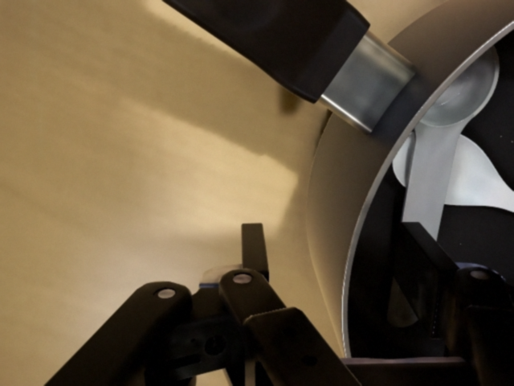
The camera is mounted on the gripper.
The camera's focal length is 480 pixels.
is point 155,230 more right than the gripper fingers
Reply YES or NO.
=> NO.
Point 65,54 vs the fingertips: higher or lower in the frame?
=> Higher.
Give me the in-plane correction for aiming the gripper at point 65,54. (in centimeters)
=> 10.6 cm to the left and 6.2 cm up.
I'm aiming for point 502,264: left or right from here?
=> Right.
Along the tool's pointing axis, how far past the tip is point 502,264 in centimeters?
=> Approx. 6.3 cm.
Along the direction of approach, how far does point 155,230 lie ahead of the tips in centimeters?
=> Approx. 6.5 cm.
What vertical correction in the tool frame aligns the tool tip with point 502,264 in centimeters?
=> 4.1 cm down.
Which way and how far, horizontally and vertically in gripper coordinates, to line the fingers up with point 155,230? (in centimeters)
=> 7.3 cm to the left and 2.1 cm down.
